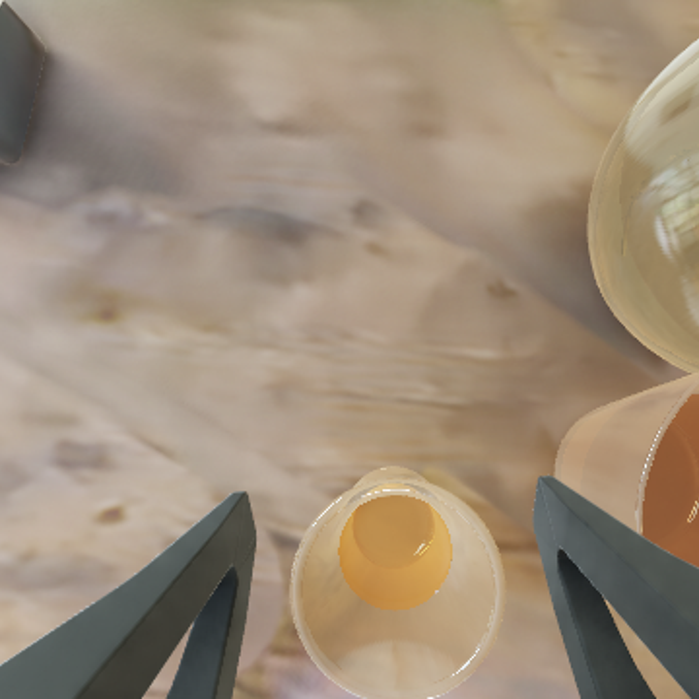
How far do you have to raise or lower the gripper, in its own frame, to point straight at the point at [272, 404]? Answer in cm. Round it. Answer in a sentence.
Go 2 cm down.

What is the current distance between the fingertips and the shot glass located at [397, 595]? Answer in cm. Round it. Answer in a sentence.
Distance is 4 cm.

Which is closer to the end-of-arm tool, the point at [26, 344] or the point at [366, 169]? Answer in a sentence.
I'd say the point at [366, 169].

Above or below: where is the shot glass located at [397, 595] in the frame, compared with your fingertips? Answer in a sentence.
In the frame, the shot glass located at [397, 595] is below the fingertips.

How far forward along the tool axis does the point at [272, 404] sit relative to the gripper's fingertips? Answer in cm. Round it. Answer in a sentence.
The point at [272, 404] is 7 cm ahead.

